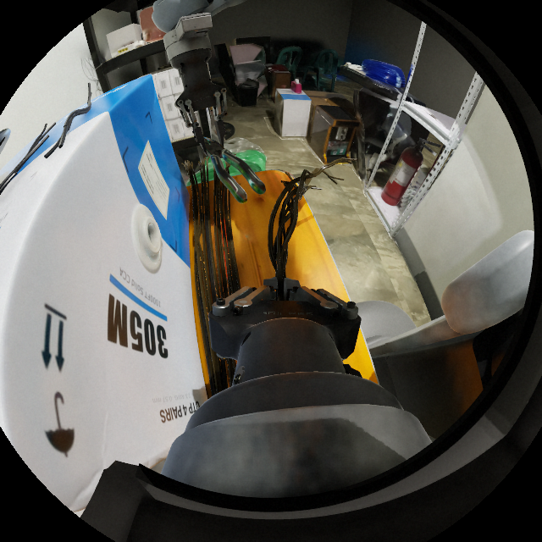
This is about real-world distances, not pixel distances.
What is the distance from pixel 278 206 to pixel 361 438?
9.90 inches

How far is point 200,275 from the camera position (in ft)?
0.94

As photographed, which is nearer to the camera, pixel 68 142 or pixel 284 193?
pixel 68 142

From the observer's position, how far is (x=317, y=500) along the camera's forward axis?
9 millimetres

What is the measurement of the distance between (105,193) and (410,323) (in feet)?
3.00

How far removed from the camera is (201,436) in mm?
31

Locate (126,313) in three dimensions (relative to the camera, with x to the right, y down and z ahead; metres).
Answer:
(-0.101, 0.030, 0.124)

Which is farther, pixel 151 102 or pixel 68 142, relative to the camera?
pixel 151 102

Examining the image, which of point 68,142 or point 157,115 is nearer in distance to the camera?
point 68,142

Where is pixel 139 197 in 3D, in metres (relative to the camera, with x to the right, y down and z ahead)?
(-0.127, -0.071, 0.173)

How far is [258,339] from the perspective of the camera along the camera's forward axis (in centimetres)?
8.5

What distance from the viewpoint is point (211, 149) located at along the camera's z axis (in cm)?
34.5

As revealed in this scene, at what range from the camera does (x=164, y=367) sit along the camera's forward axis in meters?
0.16

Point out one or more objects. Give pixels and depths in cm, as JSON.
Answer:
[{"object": "red fire extinguisher", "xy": [413, 157], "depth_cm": 91.1}]

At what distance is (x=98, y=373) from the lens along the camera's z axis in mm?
75

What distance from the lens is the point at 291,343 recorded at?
0.07 m

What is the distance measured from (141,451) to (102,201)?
15.5 cm

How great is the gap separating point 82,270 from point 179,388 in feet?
0.47
